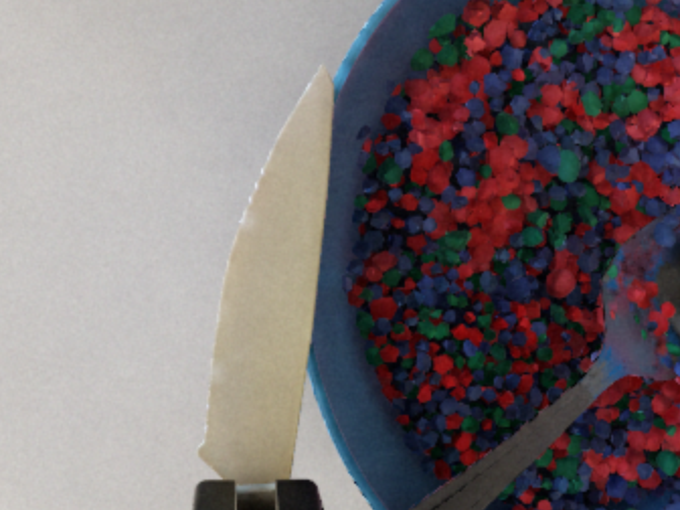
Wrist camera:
[request] How far are the spot at pixel (468,334) and the spot at pixel (148,120) from each other in inches? Just the number.
[reply] 4.2
[request] What's the distance to the spot at pixel (65,268) from the camera position in inches? Just the number.
[reply] 8.3
[request] Measure the spot at pixel (47,43) to the spot at pixel (45,347), straight line. I need it in inches. Just the number.
[reply] 3.6
[request] depth check: the spot at pixel (468,334) beyond the spot at pixel (251,173)? Return a boolean.
[reply] false
